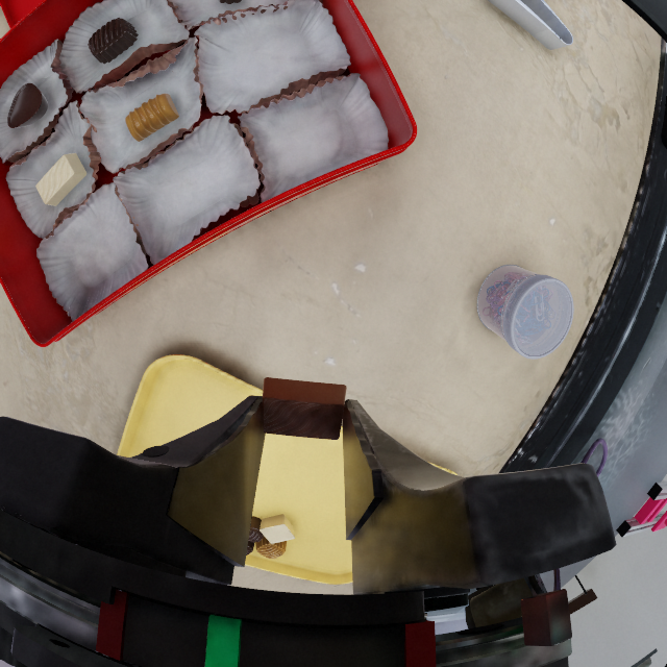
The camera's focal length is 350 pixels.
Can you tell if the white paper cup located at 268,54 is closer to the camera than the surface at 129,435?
yes
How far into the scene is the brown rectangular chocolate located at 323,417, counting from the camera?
13.6 centimetres
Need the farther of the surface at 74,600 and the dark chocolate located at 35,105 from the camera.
the dark chocolate located at 35,105
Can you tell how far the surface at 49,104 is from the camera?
15.0 centimetres
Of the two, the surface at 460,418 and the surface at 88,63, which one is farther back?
the surface at 460,418
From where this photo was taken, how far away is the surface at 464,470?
31.6 centimetres
